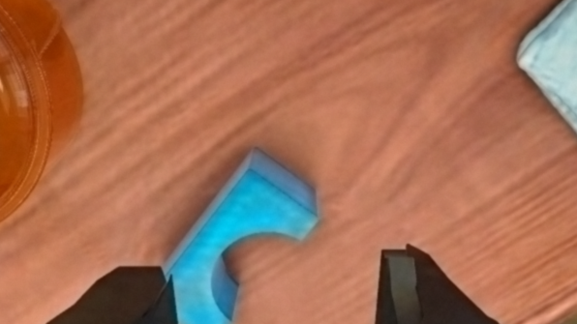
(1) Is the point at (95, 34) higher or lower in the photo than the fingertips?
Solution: higher
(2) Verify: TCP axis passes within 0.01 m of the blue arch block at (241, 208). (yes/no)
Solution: no
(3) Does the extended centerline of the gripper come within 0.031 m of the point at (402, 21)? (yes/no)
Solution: no
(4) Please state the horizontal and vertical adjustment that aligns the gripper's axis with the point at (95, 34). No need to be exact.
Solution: left: 0.07 m and up: 0.03 m
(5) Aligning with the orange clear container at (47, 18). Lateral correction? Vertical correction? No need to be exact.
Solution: left: 0.07 m and up: 0.05 m
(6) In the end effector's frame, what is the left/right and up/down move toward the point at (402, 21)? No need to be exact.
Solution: right: 0.04 m and up: 0.04 m
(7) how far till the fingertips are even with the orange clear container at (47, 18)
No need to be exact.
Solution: 0.07 m
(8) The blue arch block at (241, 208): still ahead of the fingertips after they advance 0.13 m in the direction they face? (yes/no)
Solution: no
